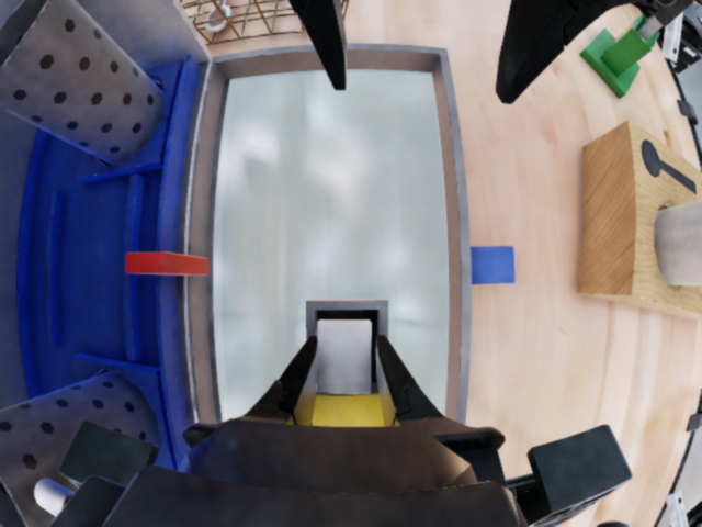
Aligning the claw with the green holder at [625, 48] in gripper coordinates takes 27.1 centimetres to the right and 19.7 centimetres up.
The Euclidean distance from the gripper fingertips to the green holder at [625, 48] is 36.7 centimetres.
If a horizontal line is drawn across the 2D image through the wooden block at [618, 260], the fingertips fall below it.
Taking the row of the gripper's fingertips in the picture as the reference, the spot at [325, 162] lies above it.
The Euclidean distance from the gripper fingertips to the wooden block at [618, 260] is 19.1 centimetres.
